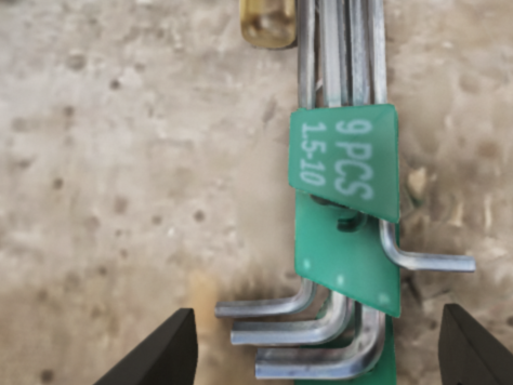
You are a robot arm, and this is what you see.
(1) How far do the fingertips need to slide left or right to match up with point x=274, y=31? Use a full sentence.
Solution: The left/right displacement of point x=274, y=31 relative to the tool tip is 1.6 centimetres left.
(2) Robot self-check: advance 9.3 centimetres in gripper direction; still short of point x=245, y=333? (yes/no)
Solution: no
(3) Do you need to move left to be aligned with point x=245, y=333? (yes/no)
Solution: yes
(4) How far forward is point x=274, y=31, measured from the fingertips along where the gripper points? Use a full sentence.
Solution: Only counting the approach direction, point x=274, y=31 is forward of the fingertip plane by 8.9 centimetres.
